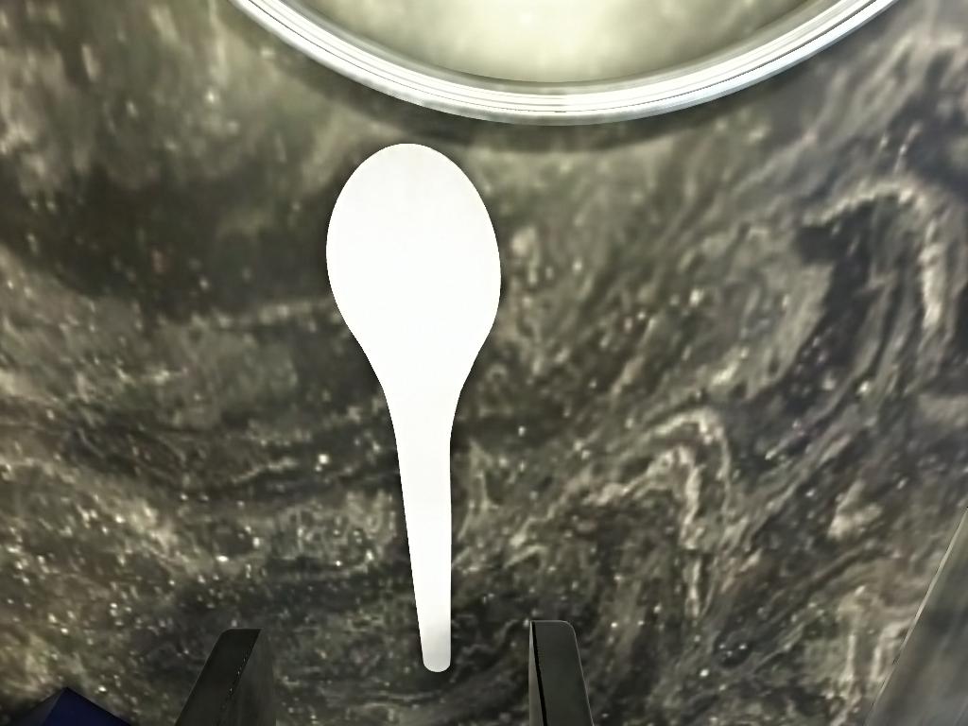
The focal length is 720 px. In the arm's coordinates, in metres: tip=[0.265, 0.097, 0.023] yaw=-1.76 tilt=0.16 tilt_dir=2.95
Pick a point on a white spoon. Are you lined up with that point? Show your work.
White spoon: at (441, 250)
Spot straight below the gripper: (425, 473)
Gap right in the image ~ 0.004 m
Gap up in the image ~ 0.053 m
Image right, in the arm's axes = (cos(yaw), sin(yaw)) = (cos(-1.76), sin(-1.76)) = (-0.188, -0.982)
Image up, in the arm's axes = (-sin(yaw), cos(yaw)) = (0.982, -0.188)
Move = gap right * image right + gap up * image up = 0.004 * (-0.188, -0.982) + 0.053 * (0.982, -0.188) = (0.051, -0.014) m
Target = tip + move = (0.265, 0.097) + (0.051, -0.014) = (0.316, 0.083) m
Length of the move = sqrt(0.051**2 + (-0.014)**2) = 0.053 m
Lined up (within 0.02 m)? 0.053 >= 0.02, so no
